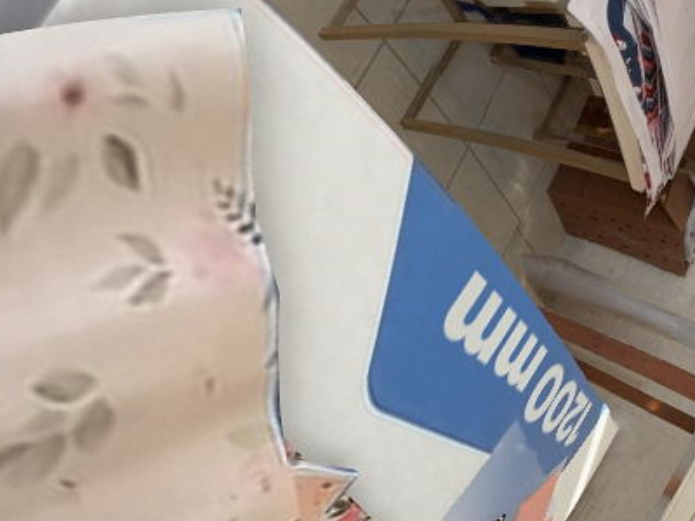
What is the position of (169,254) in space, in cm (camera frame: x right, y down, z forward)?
(-3.2, -0.1, 9.3)

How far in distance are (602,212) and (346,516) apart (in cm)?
177.0

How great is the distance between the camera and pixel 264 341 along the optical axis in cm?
11.5

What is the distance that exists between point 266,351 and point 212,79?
2.34 inches

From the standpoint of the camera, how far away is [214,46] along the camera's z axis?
0.087 meters

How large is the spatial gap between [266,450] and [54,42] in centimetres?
10.2

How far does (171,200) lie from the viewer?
90mm

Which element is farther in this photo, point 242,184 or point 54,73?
point 242,184

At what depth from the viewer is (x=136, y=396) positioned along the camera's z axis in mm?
94

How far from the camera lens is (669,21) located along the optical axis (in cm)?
59.1

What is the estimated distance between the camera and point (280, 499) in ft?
0.440

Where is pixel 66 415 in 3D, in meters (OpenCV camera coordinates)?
(-0.051, 0.028, 0.084)

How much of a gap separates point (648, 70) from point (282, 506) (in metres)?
0.760

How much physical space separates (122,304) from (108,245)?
0.012m

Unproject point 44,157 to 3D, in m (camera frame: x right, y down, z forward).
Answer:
(-0.047, -0.017, 0.072)

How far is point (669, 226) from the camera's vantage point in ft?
4.856

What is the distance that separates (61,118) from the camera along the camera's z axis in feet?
0.239

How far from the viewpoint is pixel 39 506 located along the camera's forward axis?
0.084 metres

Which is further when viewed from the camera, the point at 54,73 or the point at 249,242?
the point at 249,242

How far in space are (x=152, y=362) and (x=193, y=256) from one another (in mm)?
22
